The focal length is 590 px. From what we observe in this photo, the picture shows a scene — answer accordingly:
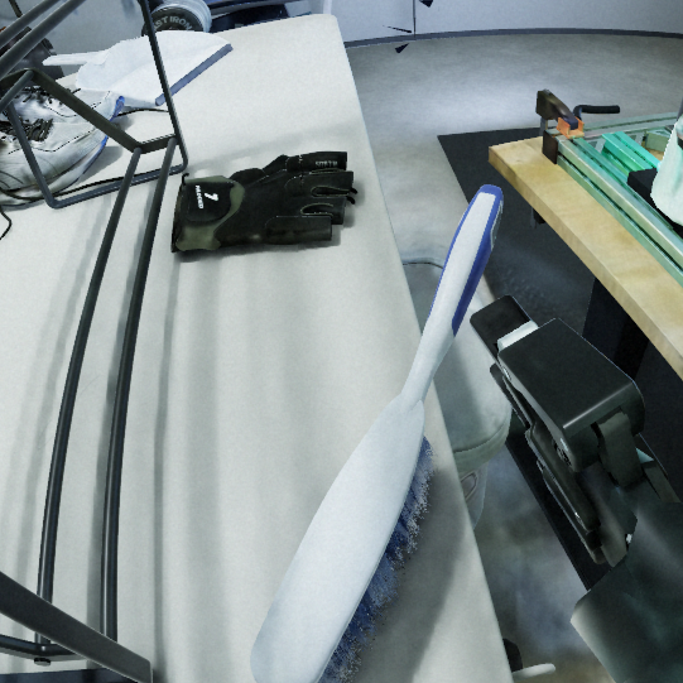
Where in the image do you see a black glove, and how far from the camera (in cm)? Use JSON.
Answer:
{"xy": [275, 191], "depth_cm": 51.6}

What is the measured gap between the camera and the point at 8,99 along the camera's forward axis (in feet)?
1.491

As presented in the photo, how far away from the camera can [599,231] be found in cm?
67.5

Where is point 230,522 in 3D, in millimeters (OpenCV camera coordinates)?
(-67, 103, 327)

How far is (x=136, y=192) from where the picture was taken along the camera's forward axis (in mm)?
612

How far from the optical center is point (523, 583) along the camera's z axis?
1.072 meters

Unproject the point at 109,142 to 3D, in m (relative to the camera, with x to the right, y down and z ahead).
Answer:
(-0.322, -0.272, 0.731)

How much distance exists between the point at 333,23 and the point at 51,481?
923mm

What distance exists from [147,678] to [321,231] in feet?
1.153

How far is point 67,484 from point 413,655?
253mm

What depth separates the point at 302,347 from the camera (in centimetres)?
41.2

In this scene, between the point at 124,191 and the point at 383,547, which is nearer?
the point at 383,547

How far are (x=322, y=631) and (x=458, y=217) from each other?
184.4 centimetres

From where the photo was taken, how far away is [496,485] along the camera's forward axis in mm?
1238

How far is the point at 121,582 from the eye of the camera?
310 mm

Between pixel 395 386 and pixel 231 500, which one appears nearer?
pixel 231 500

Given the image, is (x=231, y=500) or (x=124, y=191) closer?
(x=231, y=500)

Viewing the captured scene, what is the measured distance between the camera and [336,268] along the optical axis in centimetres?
46.6
